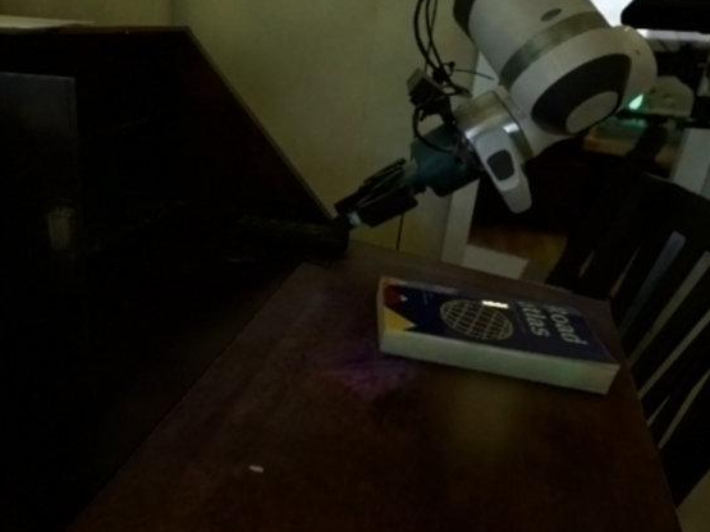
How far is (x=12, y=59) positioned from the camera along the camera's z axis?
706 mm

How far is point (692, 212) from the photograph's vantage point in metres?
0.927

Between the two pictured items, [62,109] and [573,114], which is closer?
[62,109]

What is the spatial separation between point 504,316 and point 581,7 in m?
0.280

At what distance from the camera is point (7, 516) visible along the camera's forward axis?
11.65 inches

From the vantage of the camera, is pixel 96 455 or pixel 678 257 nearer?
pixel 96 455

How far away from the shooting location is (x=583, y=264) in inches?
45.39

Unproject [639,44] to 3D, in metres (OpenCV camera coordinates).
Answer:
(0.256, -0.211, 0.567)

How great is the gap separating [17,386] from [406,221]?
0.922 meters

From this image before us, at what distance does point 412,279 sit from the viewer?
2.200 feet

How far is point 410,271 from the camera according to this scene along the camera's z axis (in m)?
0.688

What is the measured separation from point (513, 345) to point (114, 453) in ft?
1.105

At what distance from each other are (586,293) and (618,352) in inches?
18.37

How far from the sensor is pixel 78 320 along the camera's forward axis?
41.3cm

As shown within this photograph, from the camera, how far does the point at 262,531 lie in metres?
0.331

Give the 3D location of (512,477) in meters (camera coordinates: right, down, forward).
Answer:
(0.099, 0.140, 0.418)
